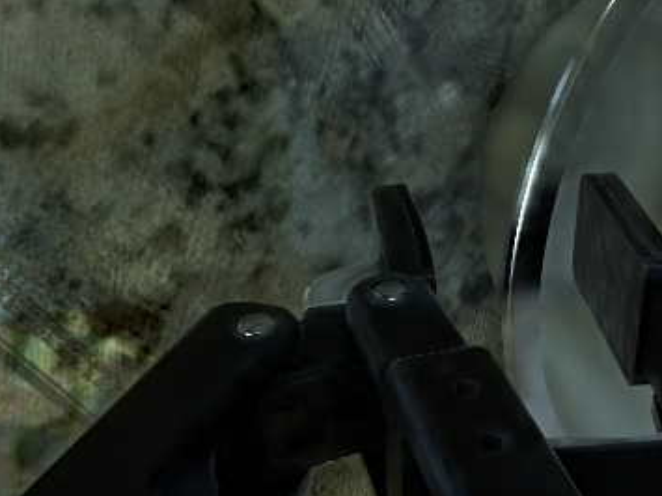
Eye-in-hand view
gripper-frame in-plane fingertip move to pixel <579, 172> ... Right: 3.2 centimeters, down: 1.1 centimeters.
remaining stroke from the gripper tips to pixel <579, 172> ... 5.1 centimeters.
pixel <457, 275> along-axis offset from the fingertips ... 3.3 centimeters.
